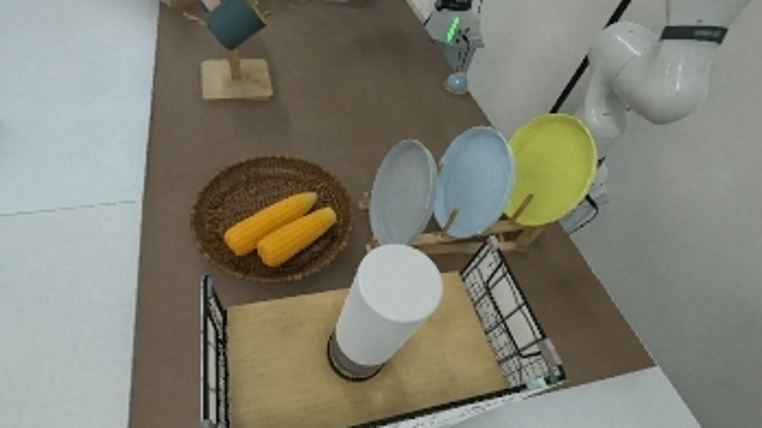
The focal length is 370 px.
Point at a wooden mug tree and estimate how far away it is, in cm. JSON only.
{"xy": [219, 88], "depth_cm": 88.2}
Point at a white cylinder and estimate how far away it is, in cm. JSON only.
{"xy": [367, 319], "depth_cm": 26.5}
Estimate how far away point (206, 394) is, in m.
0.287
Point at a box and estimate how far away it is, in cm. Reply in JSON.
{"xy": [256, 374], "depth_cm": 38.5}
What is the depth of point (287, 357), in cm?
39.9
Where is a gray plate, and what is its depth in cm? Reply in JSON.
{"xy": [398, 204], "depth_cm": 63.9}
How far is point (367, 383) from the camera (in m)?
0.393
